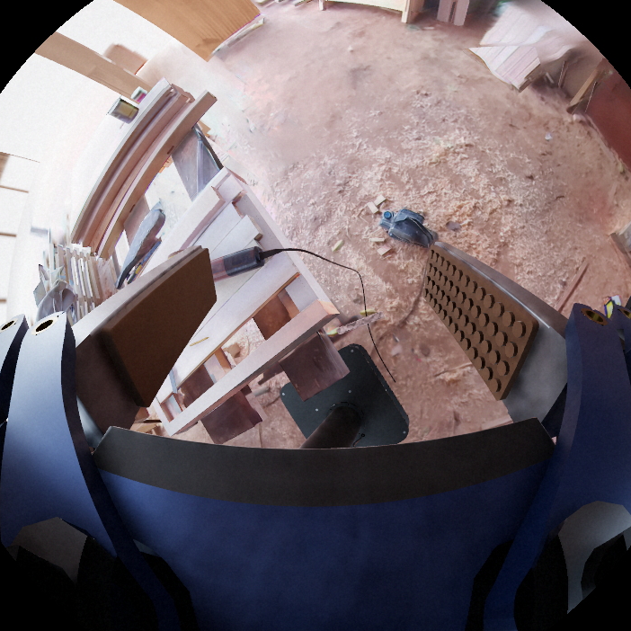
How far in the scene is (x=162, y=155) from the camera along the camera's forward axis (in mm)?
922

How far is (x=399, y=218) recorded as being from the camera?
1.356 metres

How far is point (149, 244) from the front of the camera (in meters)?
0.943

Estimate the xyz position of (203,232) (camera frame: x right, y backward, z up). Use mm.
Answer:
(-333, -722, 247)

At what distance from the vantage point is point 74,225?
1.058 metres

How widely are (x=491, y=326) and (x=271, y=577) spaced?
0.058 m

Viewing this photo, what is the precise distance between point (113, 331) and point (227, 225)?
0.721 metres

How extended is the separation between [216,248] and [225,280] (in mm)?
102

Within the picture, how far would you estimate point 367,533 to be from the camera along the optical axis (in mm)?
13

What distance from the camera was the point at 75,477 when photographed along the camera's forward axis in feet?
0.034

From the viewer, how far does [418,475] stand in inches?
0.67

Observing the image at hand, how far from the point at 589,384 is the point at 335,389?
1.237 meters

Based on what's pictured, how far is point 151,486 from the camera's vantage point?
0.050 ft

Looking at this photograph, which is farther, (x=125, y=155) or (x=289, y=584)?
(x=125, y=155)

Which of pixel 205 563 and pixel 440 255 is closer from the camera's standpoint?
pixel 205 563

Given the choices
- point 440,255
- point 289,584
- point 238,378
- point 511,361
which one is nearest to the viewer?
point 289,584

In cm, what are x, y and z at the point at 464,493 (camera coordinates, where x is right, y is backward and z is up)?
(1.1, -1.5, -1.3)
